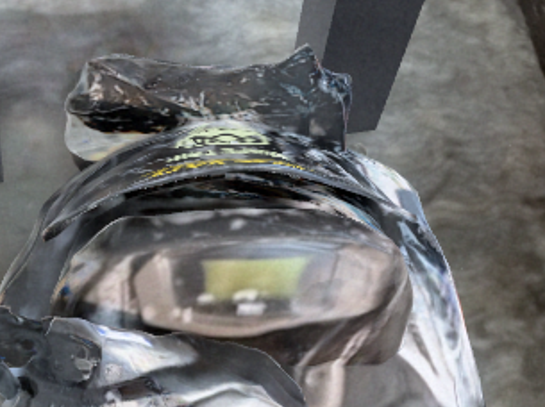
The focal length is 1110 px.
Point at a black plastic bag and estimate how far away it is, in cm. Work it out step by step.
Position in the image: (125, 104)
Opposite edges: (67, 114), (351, 95)
Apparent size = sqrt((351 - 67)^2 + (114 - 95)^2) = 285 px
Actual size: about 27.4 cm
Distance from the camera = focal length * actual size / apparent size = 1110 * 27.4 / 285 = 106.7 cm
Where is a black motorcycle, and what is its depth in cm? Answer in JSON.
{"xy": [320, 352], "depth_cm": 95.3}
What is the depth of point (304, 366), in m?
0.97
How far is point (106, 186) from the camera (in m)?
0.94
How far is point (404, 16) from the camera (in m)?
1.70
